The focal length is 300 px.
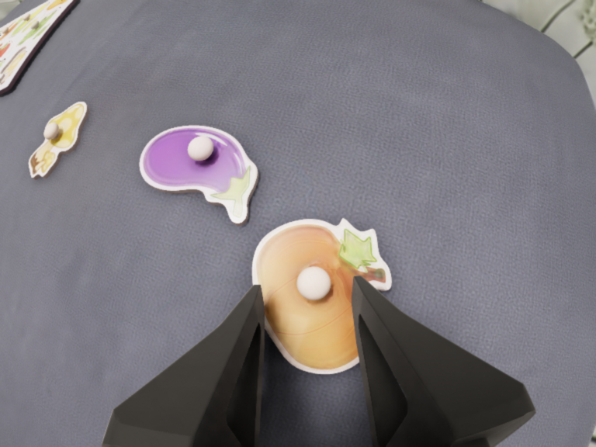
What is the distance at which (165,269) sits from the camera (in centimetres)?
13.4

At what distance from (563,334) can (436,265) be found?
9.6 centimetres

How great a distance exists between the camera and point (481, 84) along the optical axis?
16.9 cm

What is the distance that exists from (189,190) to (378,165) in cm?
9.7

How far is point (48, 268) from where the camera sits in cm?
13.5

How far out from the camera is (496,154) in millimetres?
151

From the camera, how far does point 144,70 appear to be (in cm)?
18.1

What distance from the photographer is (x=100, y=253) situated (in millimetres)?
137

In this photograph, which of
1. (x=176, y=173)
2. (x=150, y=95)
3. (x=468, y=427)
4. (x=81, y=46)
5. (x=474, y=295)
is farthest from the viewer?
(x=81, y=46)

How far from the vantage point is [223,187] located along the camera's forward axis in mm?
143

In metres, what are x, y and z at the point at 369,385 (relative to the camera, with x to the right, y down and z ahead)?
(0.023, 0.054, 0.087)

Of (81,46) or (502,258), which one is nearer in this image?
(502,258)

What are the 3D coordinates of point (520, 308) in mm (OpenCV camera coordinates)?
(116, 44, 122)

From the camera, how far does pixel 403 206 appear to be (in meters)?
0.141

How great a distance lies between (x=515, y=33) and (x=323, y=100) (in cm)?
23.2

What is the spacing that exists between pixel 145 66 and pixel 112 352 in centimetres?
19.4

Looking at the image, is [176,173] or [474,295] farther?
[176,173]

